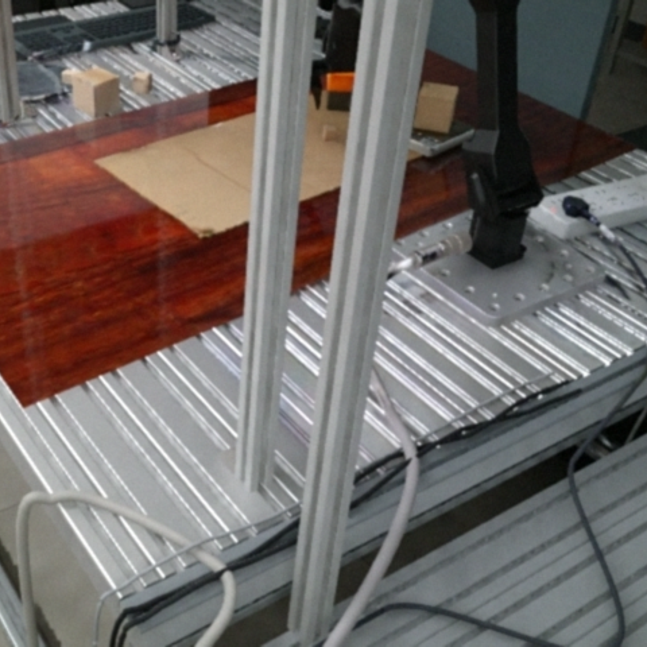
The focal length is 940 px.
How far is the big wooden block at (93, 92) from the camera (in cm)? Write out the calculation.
Real size ≈ 8.3 cm
Endpoints: (72, 92), (119, 92)
Size in the image = 119 - 72 = 47 px
Depth = focal length × real size / size in the image = 940 × 8.3 / 47 = 166.0 cm
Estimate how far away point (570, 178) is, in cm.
153.1
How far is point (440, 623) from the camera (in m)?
0.949
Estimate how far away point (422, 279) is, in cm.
127.1
